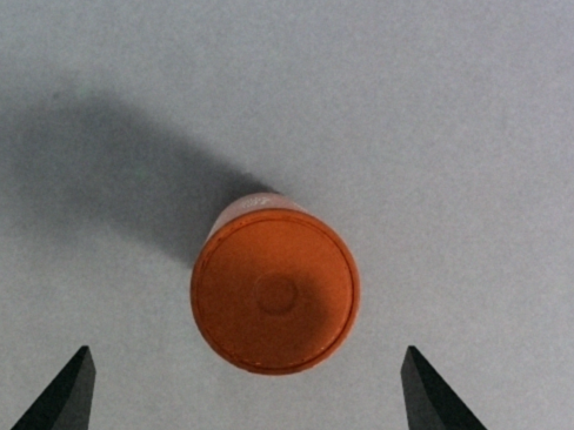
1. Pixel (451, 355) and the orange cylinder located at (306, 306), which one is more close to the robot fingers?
orange cylinder located at (306, 306)
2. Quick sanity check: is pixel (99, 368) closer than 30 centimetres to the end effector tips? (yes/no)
yes
